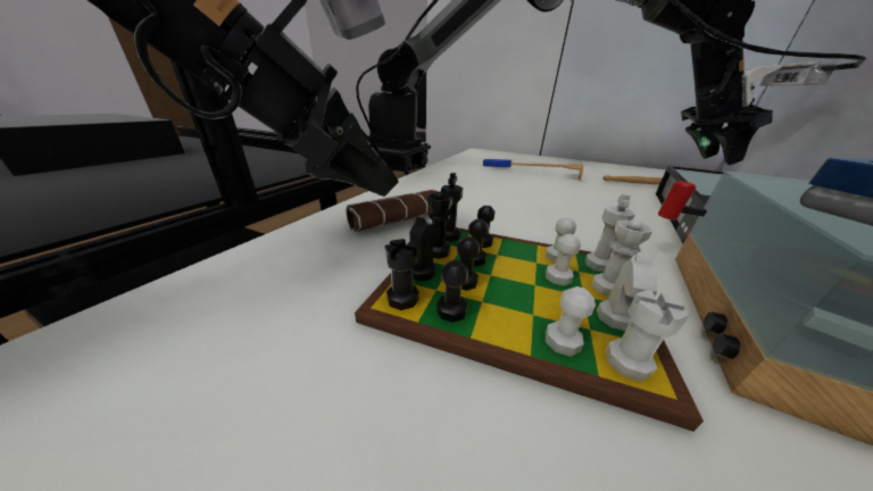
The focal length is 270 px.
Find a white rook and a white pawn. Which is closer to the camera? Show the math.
White rook: pixel (639, 335), depth ≈ 13.8 cm
White pawn: pixel (558, 274), depth ≈ 21.4 cm
Comparison: 13.8 < 21.4
Closer: white rook
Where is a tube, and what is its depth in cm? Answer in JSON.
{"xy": [417, 205], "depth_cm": 33.3}
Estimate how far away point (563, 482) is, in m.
0.11
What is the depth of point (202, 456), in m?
0.12
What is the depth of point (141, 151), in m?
0.54
